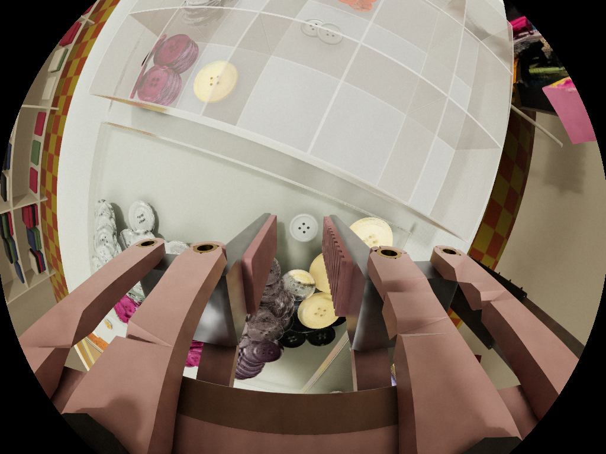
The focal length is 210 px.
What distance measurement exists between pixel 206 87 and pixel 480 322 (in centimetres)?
69.1

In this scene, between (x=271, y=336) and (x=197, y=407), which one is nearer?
(x=197, y=407)

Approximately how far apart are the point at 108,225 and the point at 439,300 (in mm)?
195

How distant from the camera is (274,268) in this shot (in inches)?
4.73

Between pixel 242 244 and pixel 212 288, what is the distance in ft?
0.09

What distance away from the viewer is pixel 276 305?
0.411 feet

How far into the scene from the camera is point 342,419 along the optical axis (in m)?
0.01

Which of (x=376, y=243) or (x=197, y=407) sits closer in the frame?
(x=197, y=407)

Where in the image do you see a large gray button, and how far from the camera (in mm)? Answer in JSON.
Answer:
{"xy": [137, 220], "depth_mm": 122}

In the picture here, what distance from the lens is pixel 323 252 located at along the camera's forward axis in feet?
0.34

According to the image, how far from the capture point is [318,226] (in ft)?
0.41

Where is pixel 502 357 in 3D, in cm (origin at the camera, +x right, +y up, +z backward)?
(50.5, -33.2, -28.5)

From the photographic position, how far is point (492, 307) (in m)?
0.02

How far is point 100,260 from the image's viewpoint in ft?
0.38

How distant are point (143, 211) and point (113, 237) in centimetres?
3.4

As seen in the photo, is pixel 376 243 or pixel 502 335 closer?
pixel 502 335

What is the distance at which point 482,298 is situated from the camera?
26 millimetres

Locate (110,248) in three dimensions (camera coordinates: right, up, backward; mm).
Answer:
(-146, -16, -113)
